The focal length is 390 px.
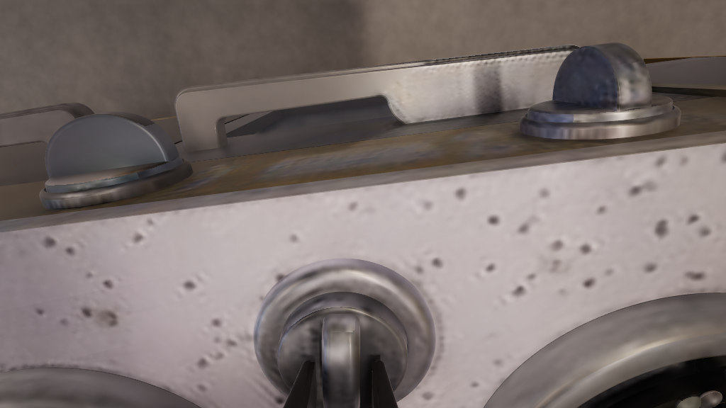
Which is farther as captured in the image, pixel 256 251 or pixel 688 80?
pixel 688 80

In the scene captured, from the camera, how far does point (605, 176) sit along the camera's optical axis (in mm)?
102

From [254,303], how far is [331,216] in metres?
0.036

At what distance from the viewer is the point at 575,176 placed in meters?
0.102

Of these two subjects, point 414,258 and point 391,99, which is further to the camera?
point 391,99

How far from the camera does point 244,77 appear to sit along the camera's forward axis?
0.670 m

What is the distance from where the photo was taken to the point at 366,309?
0.103 meters

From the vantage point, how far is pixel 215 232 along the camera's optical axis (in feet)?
0.354

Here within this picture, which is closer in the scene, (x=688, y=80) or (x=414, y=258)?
(x=414, y=258)

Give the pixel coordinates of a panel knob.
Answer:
(591, 72)

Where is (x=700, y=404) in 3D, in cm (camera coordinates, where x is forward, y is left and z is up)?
(10.2, -8.9, -5.3)

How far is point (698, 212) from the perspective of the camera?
10.6 cm

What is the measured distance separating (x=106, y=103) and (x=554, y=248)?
788 mm

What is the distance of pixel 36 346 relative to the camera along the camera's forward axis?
0.121 metres

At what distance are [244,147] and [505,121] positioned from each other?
0.141 metres

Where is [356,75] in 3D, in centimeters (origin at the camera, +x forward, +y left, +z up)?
(21.9, 0.4, 7.2)

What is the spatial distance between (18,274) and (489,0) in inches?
27.36

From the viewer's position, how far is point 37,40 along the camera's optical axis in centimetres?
65.2
